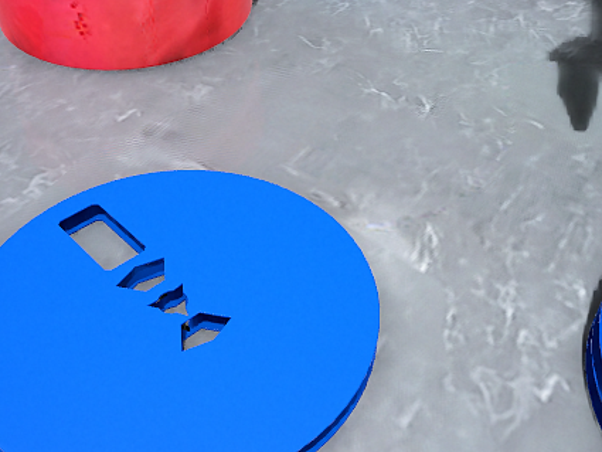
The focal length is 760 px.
Query: Estimate how far from the lens the point at (308, 322) is.
Options: 14.7 cm | 31.6 cm
Result: 31.6 cm
Query: What's the depth to the point at (441, 264)?
Options: 11.9 cm | 20.6 cm | 6.8 cm | 35.9 cm
Result: 35.9 cm
Query: distance from camera to the point at (230, 207)?
Options: 36.8 cm | 16.8 cm
Result: 36.8 cm
Query: Which is further off, the point at (177, 376) or the point at (492, 207)?
Options: the point at (177, 376) | the point at (492, 207)
Result: the point at (492, 207)
Query: Estimate the camera's range to the point at (105, 203).
Options: 36.9 cm | 18.1 cm
Result: 36.9 cm
Query: is the point at (65, 206) closer than 92 cm to the camera
Options: No | Yes
Result: Yes
Query: Using depth, how far is the point at (441, 264) from the point at (177, 376)?
Options: 39.2 cm | 23.2 cm | 13.7 cm
Result: 13.7 cm
